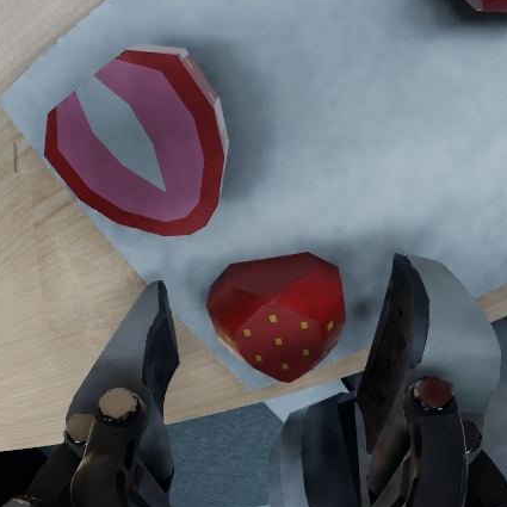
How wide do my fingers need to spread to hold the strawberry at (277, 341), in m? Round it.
0.04
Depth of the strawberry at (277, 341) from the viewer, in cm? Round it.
12
